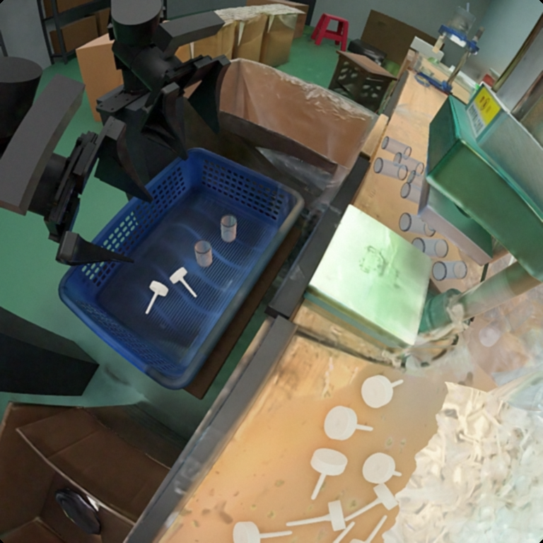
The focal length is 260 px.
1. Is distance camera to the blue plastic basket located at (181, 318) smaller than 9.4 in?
no
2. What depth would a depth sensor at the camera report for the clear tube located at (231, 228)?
19.0 in
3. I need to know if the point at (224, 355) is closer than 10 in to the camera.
no
